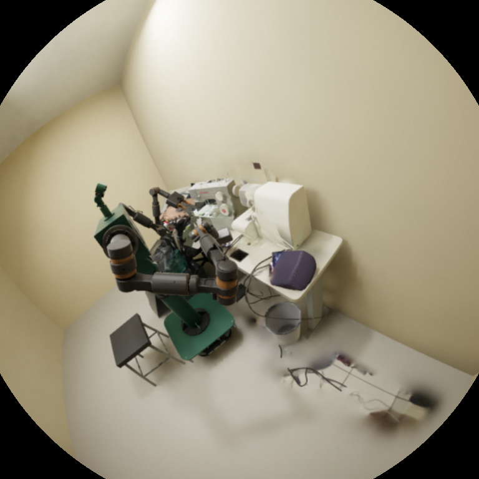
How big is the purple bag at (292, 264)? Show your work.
Real size ≈ 16.5 cm
Edges: (288, 289), (295, 250)
Size in pixels = √((295 - 288)² + (289 - 250)²) = 40 px
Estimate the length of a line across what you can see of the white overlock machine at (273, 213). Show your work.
Real size ≈ 30.3 cm
Edges: (268, 240), (281, 182)
Size in pixels = √((281 - 268)² + (240 - 182)²) = 59 px
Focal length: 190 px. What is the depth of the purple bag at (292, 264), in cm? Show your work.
Depth = focal length × real size / size in pixels = 190 × 16.5 / 40 = 78.4 cm
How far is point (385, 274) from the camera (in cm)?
74.2
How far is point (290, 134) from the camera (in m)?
0.723
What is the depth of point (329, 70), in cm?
40.7
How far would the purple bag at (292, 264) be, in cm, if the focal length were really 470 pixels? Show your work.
Depth = focal length × real size / size in pixels = 470 × 16.5 / 40 = 193.9 cm
